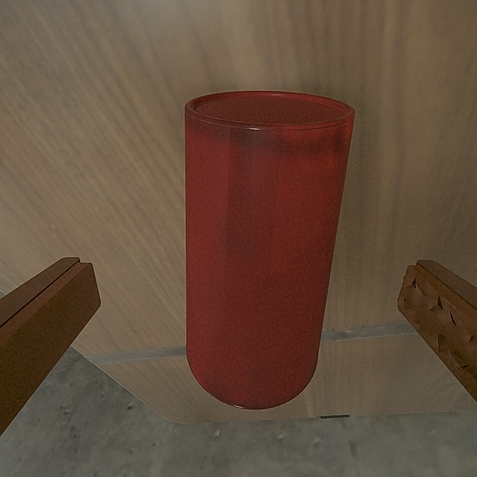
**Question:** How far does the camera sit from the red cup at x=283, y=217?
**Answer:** 8.5 centimetres

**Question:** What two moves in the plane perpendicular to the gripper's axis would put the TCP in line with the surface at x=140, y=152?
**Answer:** Left 5.1 centimetres, up 2.3 centimetres

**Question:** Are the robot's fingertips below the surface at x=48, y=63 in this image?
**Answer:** Yes

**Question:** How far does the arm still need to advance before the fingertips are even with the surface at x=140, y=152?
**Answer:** 8.5 centimetres

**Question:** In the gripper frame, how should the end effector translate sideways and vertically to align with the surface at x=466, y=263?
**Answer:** Right 14.7 centimetres, down 4.8 centimetres

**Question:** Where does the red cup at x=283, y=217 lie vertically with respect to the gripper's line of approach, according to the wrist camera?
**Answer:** Up 0.9 centimetres

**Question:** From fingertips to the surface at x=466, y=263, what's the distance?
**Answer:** 18.7 centimetres

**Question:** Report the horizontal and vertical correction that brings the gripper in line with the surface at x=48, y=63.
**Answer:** Left 8.0 centimetres, up 5.8 centimetres

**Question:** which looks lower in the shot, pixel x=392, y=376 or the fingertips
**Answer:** Pixel x=392, y=376

